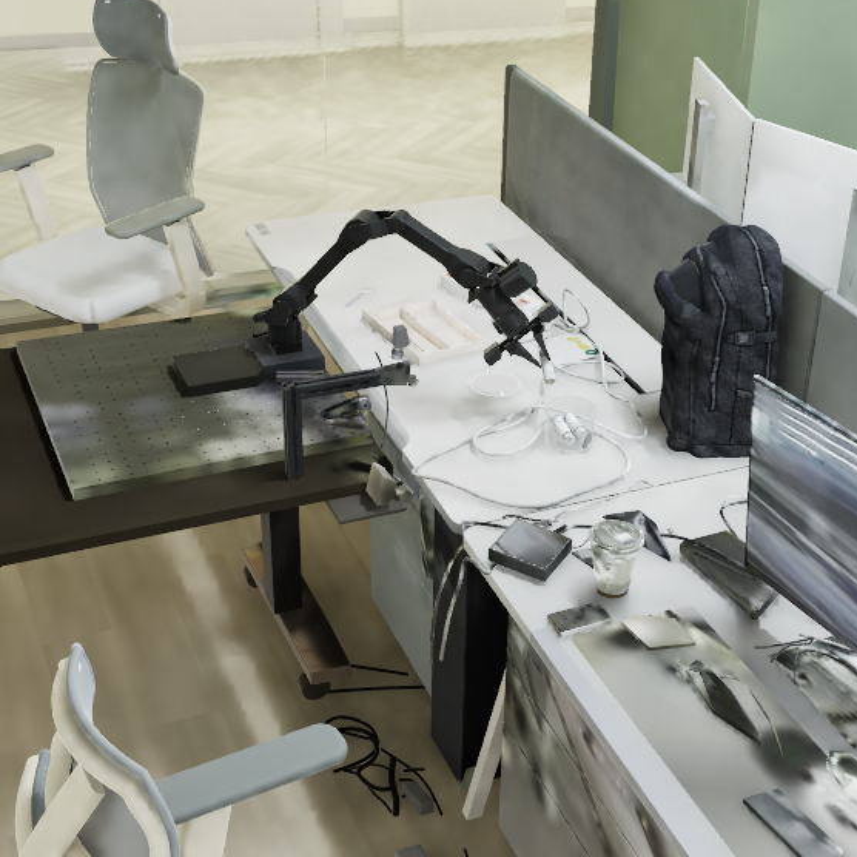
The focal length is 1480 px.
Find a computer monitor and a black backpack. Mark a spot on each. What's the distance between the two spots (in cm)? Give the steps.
Computer monitor: pixel (831, 506), depth ≈ 240.5 cm
Black backpack: pixel (712, 383), depth ≈ 307.6 cm
Difference in the image plane ≈ 25.5 cm
Depth difference = 307.6 - 240.5 = 67.1 cm
Total distance = √(difference in the image plane² + depth difference²) = √(25.5² + 67.1²) = 71.8 cm
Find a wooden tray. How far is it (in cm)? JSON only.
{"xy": [435, 321], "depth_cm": 361.8}
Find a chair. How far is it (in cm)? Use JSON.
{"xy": [82, 287], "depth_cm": 428.9}
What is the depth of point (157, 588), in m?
3.801
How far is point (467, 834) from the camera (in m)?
3.128
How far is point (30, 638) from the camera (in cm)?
359.4
